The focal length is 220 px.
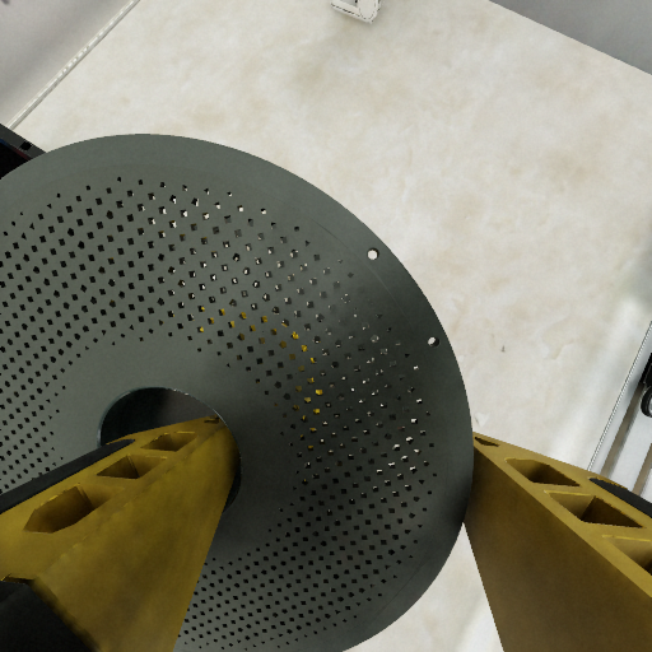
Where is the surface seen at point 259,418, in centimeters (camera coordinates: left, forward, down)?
(2.1, 6.9, 2.9)

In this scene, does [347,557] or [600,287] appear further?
[600,287]

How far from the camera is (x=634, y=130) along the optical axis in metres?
0.248

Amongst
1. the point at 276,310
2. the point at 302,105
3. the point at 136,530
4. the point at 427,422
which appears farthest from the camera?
the point at 302,105

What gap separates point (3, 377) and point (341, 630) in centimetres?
15.3

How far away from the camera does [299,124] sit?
0.250 metres

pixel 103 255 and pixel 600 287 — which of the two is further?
pixel 600 287

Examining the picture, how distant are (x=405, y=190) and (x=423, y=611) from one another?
393mm

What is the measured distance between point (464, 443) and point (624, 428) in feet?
0.961

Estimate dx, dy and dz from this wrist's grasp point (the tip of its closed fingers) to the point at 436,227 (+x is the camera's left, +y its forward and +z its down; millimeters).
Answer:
(-111, 142, -148)

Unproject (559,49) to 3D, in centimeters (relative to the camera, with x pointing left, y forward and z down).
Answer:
(-28.6, 26.5, -33.9)

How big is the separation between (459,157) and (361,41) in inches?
7.67

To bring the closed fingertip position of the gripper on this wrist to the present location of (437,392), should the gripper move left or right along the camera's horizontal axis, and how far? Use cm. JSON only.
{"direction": "right", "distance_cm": 2.5}

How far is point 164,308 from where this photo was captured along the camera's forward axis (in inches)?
2.59

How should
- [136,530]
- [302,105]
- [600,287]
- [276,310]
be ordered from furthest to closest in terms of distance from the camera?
[302,105]
[600,287]
[276,310]
[136,530]

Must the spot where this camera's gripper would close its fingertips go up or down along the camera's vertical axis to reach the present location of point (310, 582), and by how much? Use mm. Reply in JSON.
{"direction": "down", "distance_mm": 50}

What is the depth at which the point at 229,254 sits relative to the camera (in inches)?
2.40

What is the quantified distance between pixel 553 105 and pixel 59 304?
0.469 meters

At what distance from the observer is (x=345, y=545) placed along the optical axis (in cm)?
7.4

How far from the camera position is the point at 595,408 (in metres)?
0.205

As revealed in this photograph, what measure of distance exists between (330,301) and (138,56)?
446 mm

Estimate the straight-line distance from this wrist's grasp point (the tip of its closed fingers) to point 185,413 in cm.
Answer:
9.0

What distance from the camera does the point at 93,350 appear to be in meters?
0.071

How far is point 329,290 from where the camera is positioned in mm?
60

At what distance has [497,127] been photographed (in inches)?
9.81

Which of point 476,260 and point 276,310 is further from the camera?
point 476,260

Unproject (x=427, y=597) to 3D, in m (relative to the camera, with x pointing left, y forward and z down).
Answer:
(-0.086, 0.183, 0.230)
